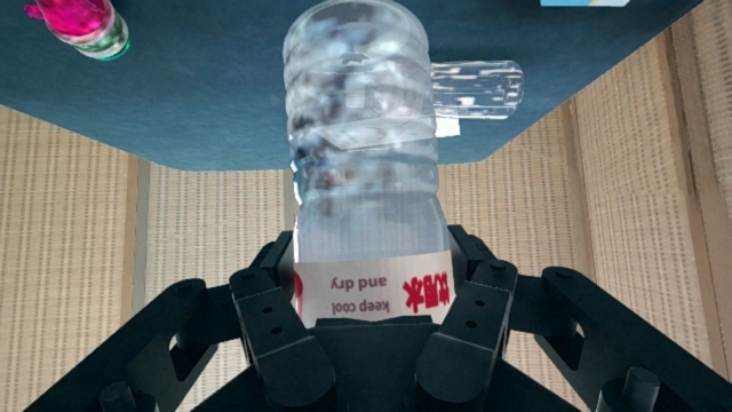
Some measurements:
Q1. What lateral offset separates the colourful feather shuttlecock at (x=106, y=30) from the gripper's fingertips? Use a full sentence.
A1. The side offset from the fingertips to the colourful feather shuttlecock works out to 176 millimetres left.

Q2. How far above or below the gripper's pointing line does the colourful feather shuttlecock sit in the in-hand camera? Use a full sentence.
A2. According to the wrist camera, the colourful feather shuttlecock sits relative to the claw's center line at 109 millimetres up.

Q3. how far forward along the gripper's pointing direction is the colourful feather shuttlecock relative to the finger tips
Use a full sentence.
A3. The axial distance from the jaws to the colourful feather shuttlecock is 104 millimetres.

